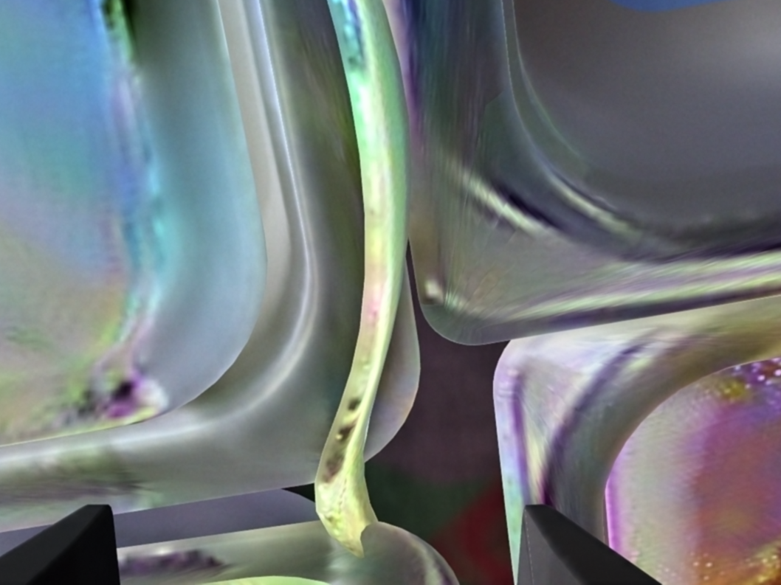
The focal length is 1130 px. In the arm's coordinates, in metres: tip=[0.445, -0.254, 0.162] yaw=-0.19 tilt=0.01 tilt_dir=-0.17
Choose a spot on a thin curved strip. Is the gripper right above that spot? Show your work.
Thin curved strip: pixel (380, 198)
Spot straight below the gripper: (323, 296)
Gap right in the image ≈ 0.009 m
Gap up in the image ≈ 0.022 m
Image right, in the arm's axes = (cos(yaw), sin(yaw)) = (cos(-0.19), sin(-0.19)) = (0.982, -0.189)
Image up, in the arm's axes = (-sin(yaw), cos(yaw)) = (0.189, 0.982)
Move = gap right * image right + gap up * image up = 0.009 * (0.982, -0.189) + 0.022 * (0.189, 0.982) = (0.013, 0.020) m
Goal = tip + move = (0.445, -0.254) + (0.013, 0.020) = (0.458, -0.234) m
Distance to move = sqrt(0.013^2 + 0.020^2) = 0.024 m
Lined up (within 0.02 m)? 0.024 >= 0.02, so no
